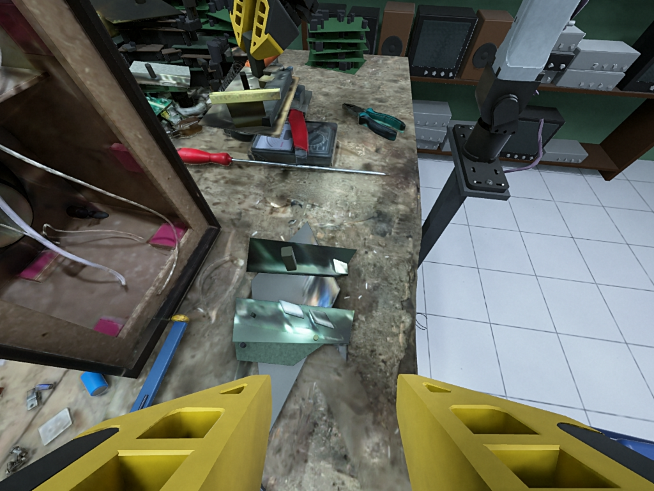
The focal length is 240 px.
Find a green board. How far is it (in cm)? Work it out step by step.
Position in the image: (292, 334)
Edges: (233, 327), (349, 339)
Size in pixels = sqrt((349 - 233)**2 + (339 - 327)**2) = 117 px
True size ~ 13.9 cm
Depth = focal length * true size / size in pixels = 240 * 13.9 / 117 = 28.5 cm
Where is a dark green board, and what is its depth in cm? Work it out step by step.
Position in the image: (333, 258)
Edges: (247, 254), (347, 265)
Size in pixels = sqrt((347 - 247)**2 + (265 - 254)**2) = 101 px
True size ~ 14.3 cm
Depth = focal length * true size / size in pixels = 240 * 14.3 / 101 = 34.0 cm
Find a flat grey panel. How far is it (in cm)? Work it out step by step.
Position in the image: (303, 288)
Edges: (251, 283), (338, 293)
Size in pixels = sqrt((338 - 251)**2 + (293 - 283)**2) = 88 px
True size ~ 11.8 cm
Depth = focal length * true size / size in pixels = 240 * 11.8 / 88 = 32.2 cm
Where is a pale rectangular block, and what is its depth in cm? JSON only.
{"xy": [152, 73], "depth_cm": 46.8}
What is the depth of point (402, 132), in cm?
52.8
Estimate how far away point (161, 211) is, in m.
0.363
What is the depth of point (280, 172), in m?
0.458
